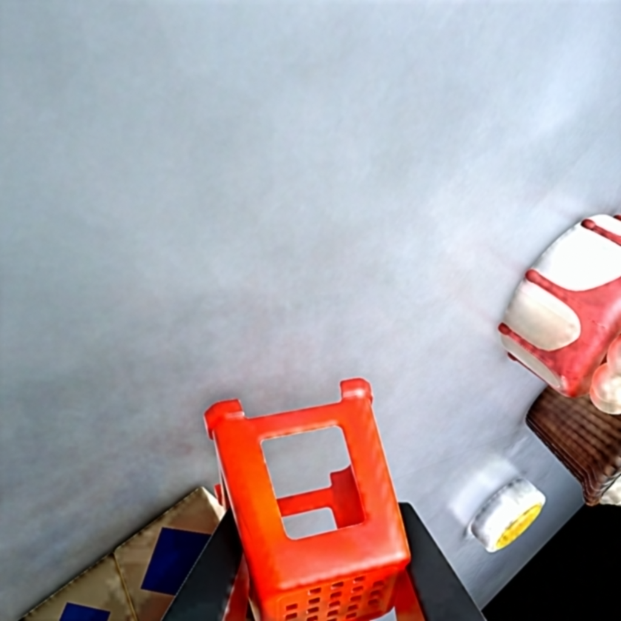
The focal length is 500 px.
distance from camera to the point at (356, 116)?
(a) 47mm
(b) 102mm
b
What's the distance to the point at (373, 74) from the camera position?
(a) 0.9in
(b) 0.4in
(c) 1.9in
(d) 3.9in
d
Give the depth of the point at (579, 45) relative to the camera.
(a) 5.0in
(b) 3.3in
a
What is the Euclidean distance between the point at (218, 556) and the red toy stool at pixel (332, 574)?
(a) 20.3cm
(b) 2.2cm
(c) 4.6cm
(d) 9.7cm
b
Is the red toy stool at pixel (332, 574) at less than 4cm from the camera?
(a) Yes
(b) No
b
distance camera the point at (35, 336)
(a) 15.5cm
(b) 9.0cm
b
